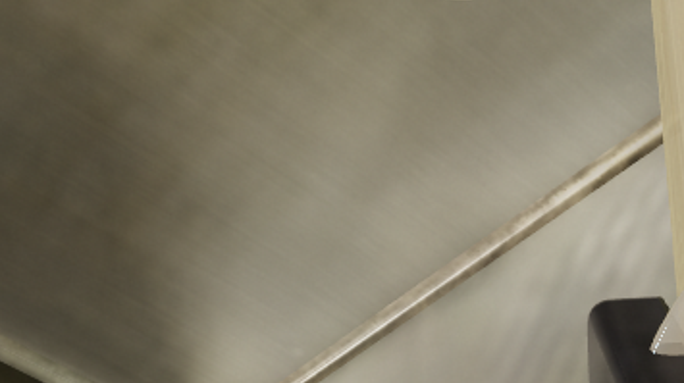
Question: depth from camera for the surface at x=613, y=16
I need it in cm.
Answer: About 48.1 cm.

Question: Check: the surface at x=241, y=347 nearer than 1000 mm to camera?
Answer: yes

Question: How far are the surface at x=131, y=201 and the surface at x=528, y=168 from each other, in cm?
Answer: Roughly 12.9 cm in a straight line.

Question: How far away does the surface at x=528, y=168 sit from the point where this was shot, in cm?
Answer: That's 52.3 cm.

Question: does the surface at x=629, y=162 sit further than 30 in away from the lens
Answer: no

